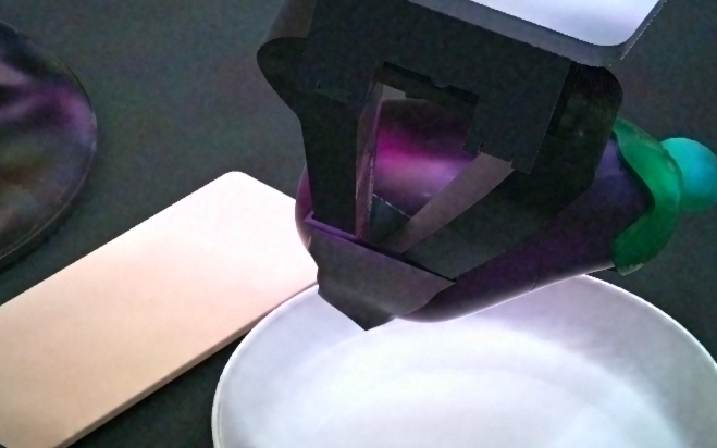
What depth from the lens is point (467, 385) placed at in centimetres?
59.7

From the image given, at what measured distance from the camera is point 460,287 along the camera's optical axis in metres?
0.522

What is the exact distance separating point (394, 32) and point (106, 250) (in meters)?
0.230

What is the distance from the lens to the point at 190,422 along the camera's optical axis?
0.593 m

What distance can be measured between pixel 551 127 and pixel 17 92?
0.238 m

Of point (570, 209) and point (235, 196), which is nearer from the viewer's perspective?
point (570, 209)

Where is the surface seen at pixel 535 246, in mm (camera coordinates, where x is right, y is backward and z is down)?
(31, -528, 4)

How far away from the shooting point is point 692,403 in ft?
1.911

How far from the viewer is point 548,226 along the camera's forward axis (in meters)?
0.527

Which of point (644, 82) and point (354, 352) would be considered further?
point (644, 82)

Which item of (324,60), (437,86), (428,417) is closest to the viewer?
(324,60)

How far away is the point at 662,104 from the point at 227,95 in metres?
0.097

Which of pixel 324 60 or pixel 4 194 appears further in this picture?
pixel 4 194

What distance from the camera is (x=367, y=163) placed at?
48.7 centimetres

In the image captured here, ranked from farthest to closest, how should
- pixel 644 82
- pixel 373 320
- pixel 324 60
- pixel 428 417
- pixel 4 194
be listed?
pixel 644 82, pixel 4 194, pixel 428 417, pixel 373 320, pixel 324 60

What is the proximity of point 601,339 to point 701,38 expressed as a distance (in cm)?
12.6

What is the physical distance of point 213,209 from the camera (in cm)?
64.4

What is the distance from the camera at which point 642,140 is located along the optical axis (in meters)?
0.541

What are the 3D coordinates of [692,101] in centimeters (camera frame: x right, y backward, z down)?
(7.4, -68.1, -2.7)

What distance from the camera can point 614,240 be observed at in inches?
21.15

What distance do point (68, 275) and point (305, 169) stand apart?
10.8cm

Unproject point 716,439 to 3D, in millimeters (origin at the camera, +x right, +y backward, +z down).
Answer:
(67, -573, 40)

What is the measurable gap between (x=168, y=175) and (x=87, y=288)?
0.049 meters
